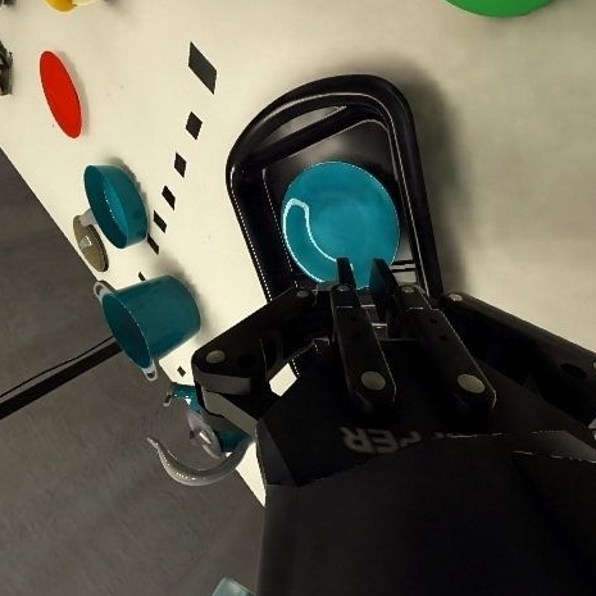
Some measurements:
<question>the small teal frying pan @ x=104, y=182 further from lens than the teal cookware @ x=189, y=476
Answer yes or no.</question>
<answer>Yes</answer>
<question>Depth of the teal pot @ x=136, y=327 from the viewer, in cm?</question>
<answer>43.8 cm</answer>
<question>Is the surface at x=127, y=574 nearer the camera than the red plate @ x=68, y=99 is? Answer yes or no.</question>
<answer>No</answer>
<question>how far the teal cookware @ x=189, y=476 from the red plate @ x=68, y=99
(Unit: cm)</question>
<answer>50.6 cm</answer>
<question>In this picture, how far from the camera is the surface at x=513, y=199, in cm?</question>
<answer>14.8 cm</answer>
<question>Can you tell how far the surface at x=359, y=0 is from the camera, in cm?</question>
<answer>14.3 cm</answer>
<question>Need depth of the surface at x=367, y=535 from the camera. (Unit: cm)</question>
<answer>3.8 cm</answer>
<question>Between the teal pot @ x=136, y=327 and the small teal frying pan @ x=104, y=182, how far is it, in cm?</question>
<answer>22.1 cm</answer>
